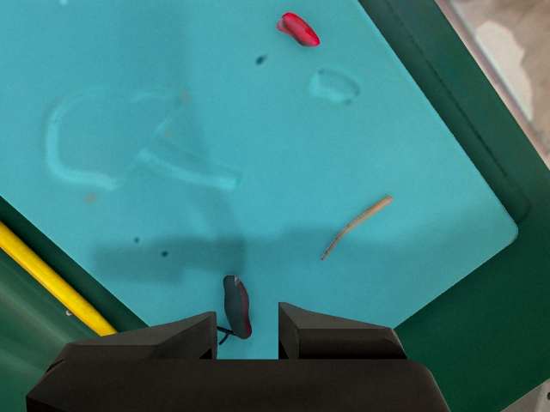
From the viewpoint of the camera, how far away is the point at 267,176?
0.617ft

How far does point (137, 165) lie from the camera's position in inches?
7.19

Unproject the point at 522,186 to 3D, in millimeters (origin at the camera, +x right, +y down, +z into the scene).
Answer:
(96, -7, 209)

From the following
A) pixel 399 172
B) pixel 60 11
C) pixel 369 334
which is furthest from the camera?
pixel 399 172

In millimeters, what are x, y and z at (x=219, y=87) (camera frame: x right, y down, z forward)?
(-18, -39, 176)

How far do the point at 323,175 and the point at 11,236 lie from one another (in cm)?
11.3

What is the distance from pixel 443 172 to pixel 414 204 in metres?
0.015

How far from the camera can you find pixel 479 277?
22.1cm

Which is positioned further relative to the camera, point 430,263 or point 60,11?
point 430,263

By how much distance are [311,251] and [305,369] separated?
10.5 centimetres

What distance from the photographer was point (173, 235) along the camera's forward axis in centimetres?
19.3

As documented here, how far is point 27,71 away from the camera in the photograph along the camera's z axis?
0.556 feet

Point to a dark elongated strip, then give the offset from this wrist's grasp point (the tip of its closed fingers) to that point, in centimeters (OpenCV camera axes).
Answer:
[235,303], offset (-0.6, -0.3, 2.2)

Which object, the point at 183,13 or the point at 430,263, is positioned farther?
the point at 430,263

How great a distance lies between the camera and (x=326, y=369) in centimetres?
9.5

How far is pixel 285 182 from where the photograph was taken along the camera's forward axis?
18.9cm

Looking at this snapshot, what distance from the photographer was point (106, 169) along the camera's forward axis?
18.2 cm

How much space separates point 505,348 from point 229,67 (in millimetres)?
169
